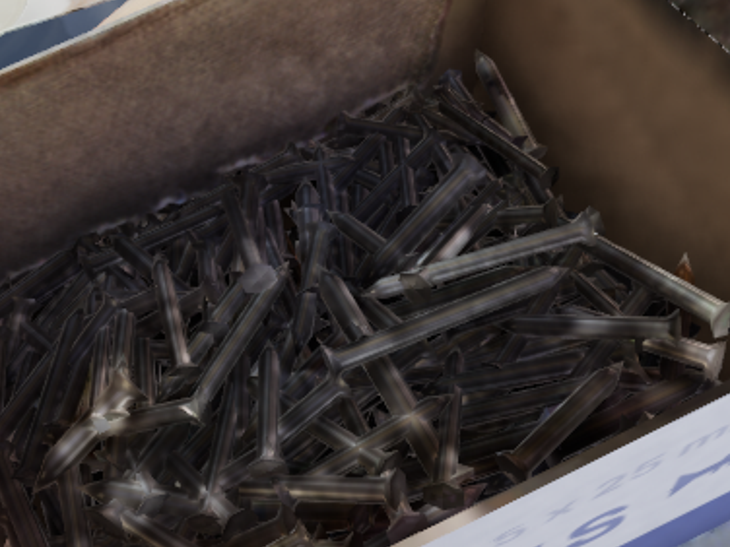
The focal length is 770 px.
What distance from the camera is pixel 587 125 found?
4.89 inches

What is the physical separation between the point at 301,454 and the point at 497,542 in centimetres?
3.6

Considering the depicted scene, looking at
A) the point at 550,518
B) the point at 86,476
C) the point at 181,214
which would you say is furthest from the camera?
the point at 181,214

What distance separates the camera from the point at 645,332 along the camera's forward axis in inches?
4.05

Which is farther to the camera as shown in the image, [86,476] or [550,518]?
[86,476]

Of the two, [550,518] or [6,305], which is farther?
[6,305]

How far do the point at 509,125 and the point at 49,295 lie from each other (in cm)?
8.3

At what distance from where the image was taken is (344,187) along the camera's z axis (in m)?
0.131

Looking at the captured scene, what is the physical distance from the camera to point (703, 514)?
109 mm

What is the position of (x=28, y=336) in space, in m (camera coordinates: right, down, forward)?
(-0.054, 0.010, 0.120)

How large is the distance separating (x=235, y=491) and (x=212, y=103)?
0.062m

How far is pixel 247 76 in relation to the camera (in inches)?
4.87

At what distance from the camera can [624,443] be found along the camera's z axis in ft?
0.222

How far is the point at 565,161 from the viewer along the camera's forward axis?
13.5cm

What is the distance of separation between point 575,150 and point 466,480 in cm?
6.1

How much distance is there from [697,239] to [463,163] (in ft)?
0.116

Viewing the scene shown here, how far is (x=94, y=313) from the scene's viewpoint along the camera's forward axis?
120 millimetres

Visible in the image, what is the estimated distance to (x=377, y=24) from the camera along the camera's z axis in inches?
5.01

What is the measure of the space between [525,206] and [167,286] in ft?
0.183

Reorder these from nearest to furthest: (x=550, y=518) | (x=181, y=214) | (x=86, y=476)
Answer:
(x=550, y=518) → (x=86, y=476) → (x=181, y=214)

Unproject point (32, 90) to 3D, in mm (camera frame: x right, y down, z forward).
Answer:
(-48, -26, 108)

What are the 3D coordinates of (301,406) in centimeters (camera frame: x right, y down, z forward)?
(-0.8, 1.8, 10.2)
